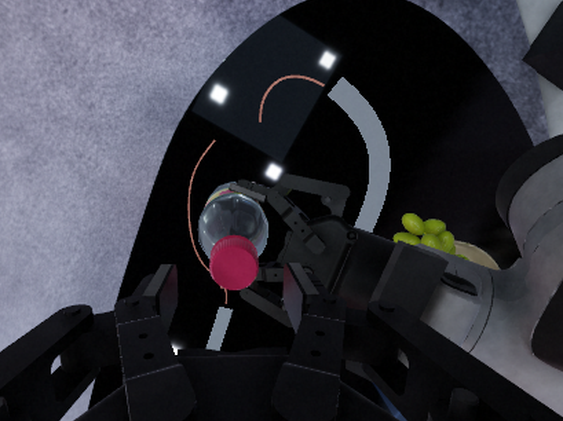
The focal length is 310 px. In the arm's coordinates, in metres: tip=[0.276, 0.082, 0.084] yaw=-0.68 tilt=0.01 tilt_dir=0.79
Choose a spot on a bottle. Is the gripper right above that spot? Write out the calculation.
Bottle: pixel (222, 212)
Spot straight below the gripper: (230, 261)
Offset right in the image ~ -0.006 m
Offset up in the image ~ 0.018 m
Image right, in the arm's axes = (cos(yaw), sin(yaw)) = (cos(-0.68), sin(-0.68)) = (0.778, -0.629)
Image up, in the arm's axes = (-sin(yaw), cos(yaw)) = (0.629, 0.778)
Move = offset right * image right + offset up * image up = -0.006 * (0.778, -0.629) + 0.018 * (0.629, 0.778) = (0.007, 0.018) m
Goal = tip + move = (0.276, 0.082) + (0.007, 0.018) = (0.283, 0.100) m
Distance to move = sqrt(0.007**2 + 0.018**2) = 0.019 m
Lined up (within 0.02 m)? 0.019 < 0.02, so yes
